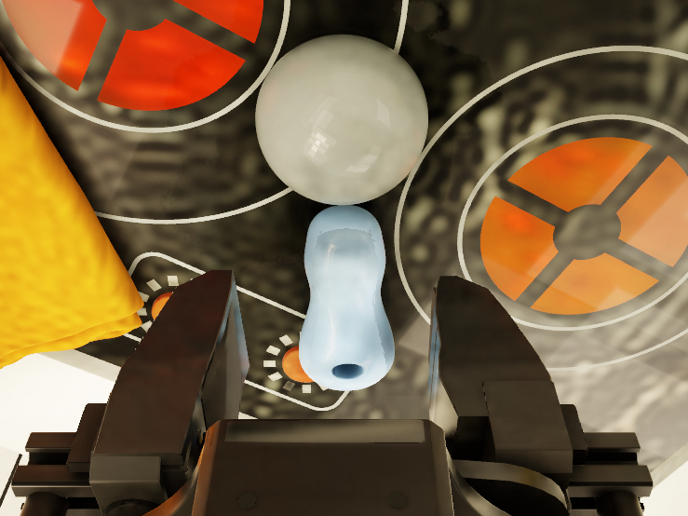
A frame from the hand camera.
Depth reading at the blue-handled toy at (332,108)? Answer in cm. Just the number. -> 15.1
Tell me if the spot at (578,158) is nearer to the camera than 30 cm. -> Yes.
The spot at (162,183) is how far from the camera? Answer in cm. Just the number. -> 17.9
Give the depth of the spot at (218,451) relative to the camera. Answer in cm. Just the number. -> 9.1
the depth at the spot at (272,411)? Answer in cm. Just the number. -> 22.2
Depth estimate for the spot at (527,144), please. Answer in cm. Just the number. -> 17.4
